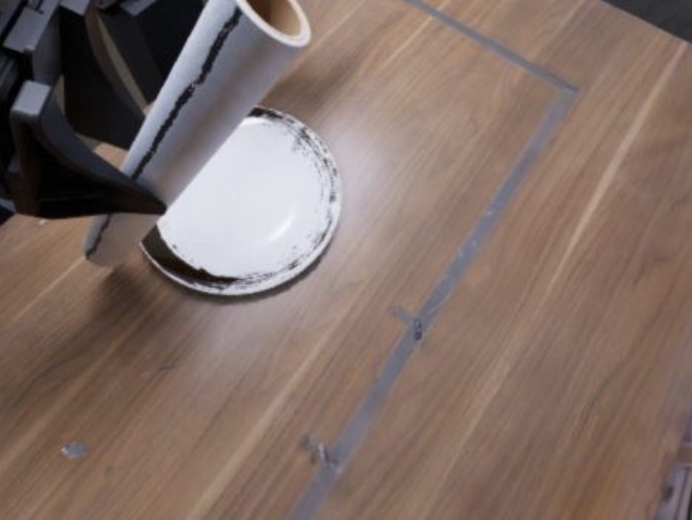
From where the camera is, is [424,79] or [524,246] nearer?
[524,246]

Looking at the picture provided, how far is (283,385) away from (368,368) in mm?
94

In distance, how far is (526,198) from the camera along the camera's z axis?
1.631ft

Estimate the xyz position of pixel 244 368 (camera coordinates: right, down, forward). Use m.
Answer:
(-0.115, 0.116, 0.382)

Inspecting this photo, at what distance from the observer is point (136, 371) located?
0.361 m

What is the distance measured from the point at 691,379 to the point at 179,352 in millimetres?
565

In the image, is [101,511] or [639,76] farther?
[639,76]

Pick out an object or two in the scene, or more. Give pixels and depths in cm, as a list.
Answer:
- white cylindrical roll (222, 76): 14.9 cm

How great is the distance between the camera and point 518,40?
58.0 cm

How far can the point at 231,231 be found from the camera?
41.6cm

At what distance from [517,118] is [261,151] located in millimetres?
374

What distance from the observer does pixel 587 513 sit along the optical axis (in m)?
0.406

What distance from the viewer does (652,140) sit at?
1.826ft

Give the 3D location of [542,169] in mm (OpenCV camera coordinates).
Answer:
(260, -129, 515)

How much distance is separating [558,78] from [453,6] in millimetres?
205

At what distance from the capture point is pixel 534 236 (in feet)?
1.586

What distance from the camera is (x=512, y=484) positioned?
15.76 inches

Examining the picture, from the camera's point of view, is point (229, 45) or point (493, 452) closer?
point (229, 45)
